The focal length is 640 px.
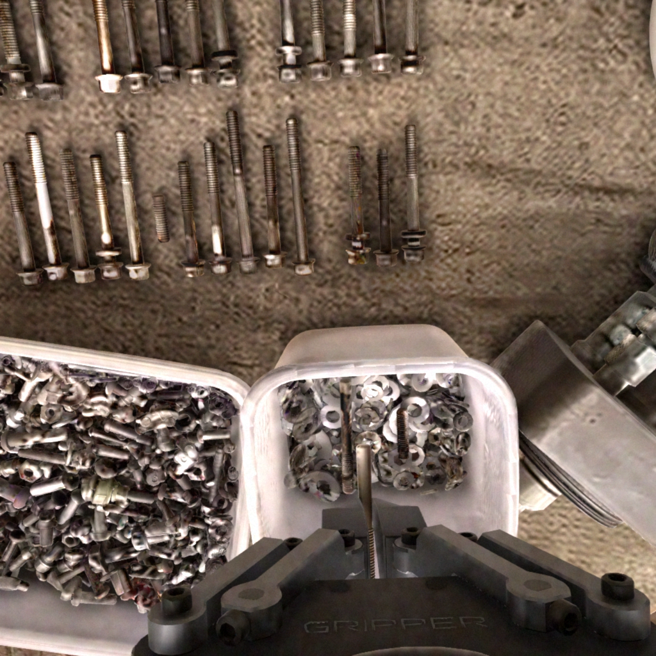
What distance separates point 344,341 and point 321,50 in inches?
4.51

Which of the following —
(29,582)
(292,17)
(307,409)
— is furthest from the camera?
(29,582)

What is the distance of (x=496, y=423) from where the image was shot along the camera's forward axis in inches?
9.40

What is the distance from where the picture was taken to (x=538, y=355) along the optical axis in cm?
25.4

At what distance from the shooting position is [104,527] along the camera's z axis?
28.7 centimetres

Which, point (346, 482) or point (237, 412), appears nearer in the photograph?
point (237, 412)

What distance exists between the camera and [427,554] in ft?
0.48

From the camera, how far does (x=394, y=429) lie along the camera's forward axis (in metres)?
0.29

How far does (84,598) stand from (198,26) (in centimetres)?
25.6

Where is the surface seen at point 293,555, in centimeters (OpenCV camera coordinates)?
(-0.7, 4.8, 13.4)

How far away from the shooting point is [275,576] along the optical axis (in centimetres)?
12.4

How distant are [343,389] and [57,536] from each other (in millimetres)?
158

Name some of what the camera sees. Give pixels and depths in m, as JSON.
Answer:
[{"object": "bolt", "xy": [200, 74], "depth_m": 0.250}]

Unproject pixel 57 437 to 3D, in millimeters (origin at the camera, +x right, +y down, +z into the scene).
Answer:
(-115, 47, 274)

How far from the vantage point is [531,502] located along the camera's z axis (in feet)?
0.86

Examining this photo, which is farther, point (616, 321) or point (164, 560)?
point (164, 560)

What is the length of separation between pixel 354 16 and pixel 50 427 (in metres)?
0.21

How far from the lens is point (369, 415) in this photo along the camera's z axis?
289mm
